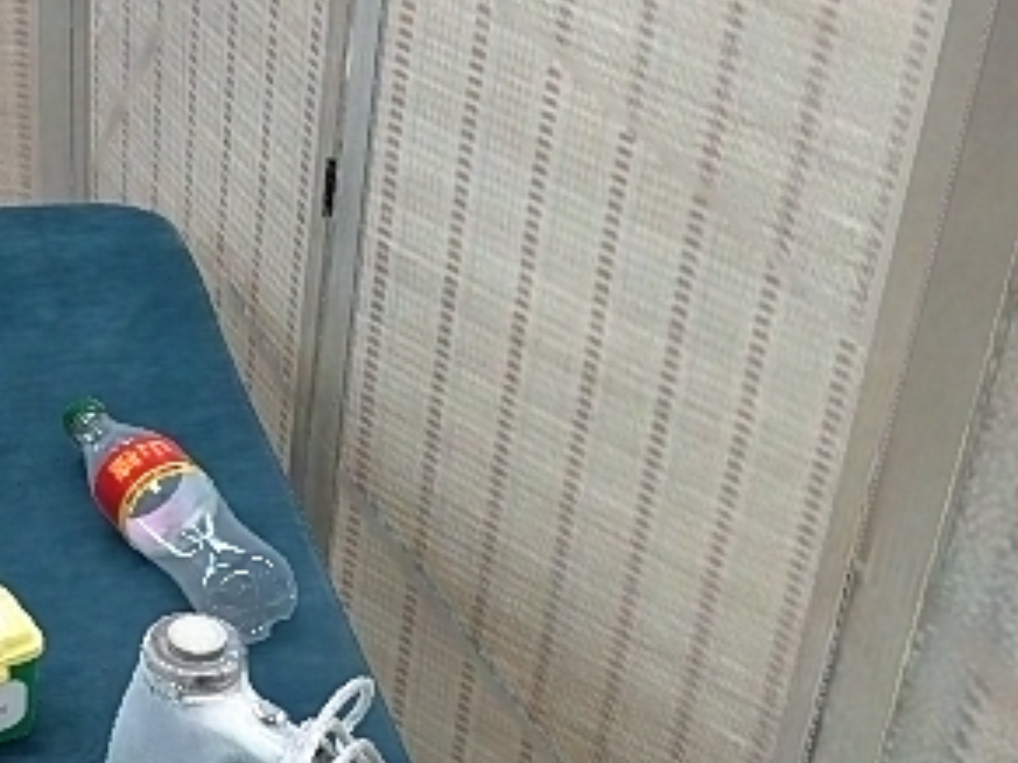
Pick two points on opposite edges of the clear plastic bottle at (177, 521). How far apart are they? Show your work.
Physical size ≈ 6.0 cm
Edges: (143, 554), (214, 486)
Size in the image = √((214 - 143)² + (554 - 486)²) = 98 px
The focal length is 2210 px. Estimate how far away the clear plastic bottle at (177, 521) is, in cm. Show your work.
Distance = focal length · physical size / size in the image = 2210 · 6.0 / 98 = 135.3 cm
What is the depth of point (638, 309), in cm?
151.4
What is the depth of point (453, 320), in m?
1.62
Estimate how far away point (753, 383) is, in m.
1.48
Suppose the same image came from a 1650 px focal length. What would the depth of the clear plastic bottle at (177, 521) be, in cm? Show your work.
Distance = focal length · physical size / size in the image = 1650 · 6.0 / 98 = 101.0 cm
